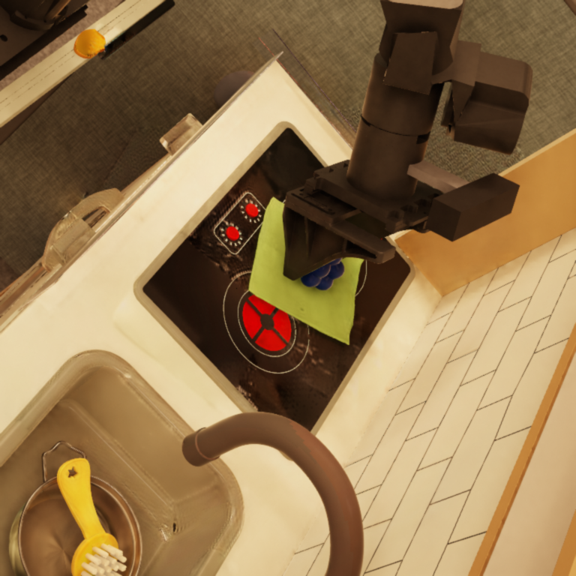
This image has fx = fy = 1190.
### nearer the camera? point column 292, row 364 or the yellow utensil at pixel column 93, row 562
The closer one is the yellow utensil at pixel column 93, row 562.

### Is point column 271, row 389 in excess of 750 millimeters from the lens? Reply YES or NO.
YES.

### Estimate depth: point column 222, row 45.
About 1248 millimeters from the camera.

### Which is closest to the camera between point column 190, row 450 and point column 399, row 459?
Going with point column 190, row 450.

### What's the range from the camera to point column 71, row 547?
Somewhere near 859 millimeters.

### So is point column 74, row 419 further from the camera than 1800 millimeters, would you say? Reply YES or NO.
NO.

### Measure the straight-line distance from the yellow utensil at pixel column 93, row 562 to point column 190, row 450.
Around 133 millimeters, point to point.

